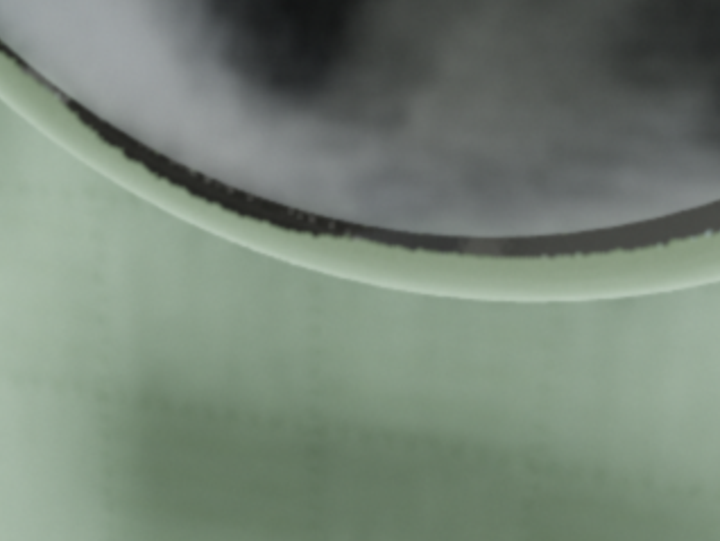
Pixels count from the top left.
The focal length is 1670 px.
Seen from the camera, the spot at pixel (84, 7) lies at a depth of 10.2 centimetres.
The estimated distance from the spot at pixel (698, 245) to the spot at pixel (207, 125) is 3.2 centimetres.
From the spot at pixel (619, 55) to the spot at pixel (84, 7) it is 3.3 centimetres.
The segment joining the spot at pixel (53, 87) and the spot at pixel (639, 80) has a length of 3.8 centimetres.
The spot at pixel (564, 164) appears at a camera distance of 10.0 centimetres.
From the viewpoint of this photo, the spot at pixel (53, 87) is 10.9 centimetres away.
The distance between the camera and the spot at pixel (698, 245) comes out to 10.6 centimetres.
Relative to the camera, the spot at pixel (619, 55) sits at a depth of 9.4 centimetres.
